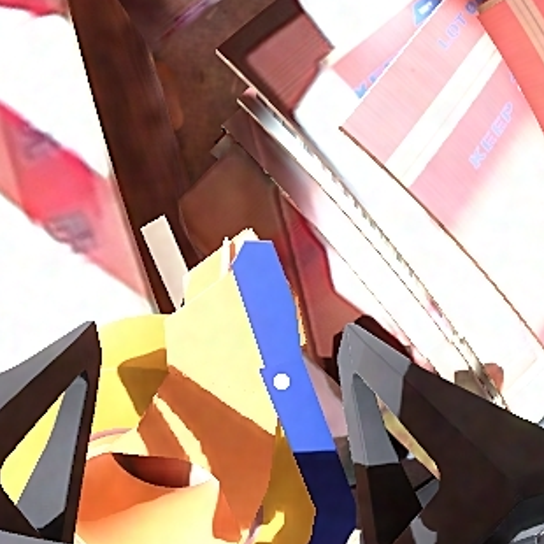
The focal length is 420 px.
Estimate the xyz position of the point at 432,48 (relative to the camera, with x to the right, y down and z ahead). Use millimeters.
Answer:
(106, -140, 227)

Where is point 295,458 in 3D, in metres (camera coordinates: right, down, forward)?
(0.009, 0.063, 0.132)

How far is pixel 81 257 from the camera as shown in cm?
17.0

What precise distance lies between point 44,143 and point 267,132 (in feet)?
0.586

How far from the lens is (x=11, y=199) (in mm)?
161

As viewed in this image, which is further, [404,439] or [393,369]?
[404,439]

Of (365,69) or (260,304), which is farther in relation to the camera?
(365,69)

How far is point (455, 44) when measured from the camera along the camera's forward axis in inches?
8.95

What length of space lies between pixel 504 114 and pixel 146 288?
9.85 inches

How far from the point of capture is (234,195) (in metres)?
0.322

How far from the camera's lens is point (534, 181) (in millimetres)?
251

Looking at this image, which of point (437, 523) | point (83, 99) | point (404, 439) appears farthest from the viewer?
point (404, 439)

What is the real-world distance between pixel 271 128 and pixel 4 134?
7.17 inches

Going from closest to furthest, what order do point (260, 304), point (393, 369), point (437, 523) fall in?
point (437, 523)
point (393, 369)
point (260, 304)

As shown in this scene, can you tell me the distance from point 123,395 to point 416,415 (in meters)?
0.092

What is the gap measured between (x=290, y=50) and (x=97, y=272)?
0.577 feet

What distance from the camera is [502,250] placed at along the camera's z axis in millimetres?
258

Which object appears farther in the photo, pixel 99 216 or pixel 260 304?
pixel 99 216

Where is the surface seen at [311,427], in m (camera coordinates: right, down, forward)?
(0.014, 0.051, 0.130)

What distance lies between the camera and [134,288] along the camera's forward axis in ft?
0.575

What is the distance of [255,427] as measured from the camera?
129 millimetres

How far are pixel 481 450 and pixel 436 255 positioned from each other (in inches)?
9.13

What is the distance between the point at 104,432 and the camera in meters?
0.128
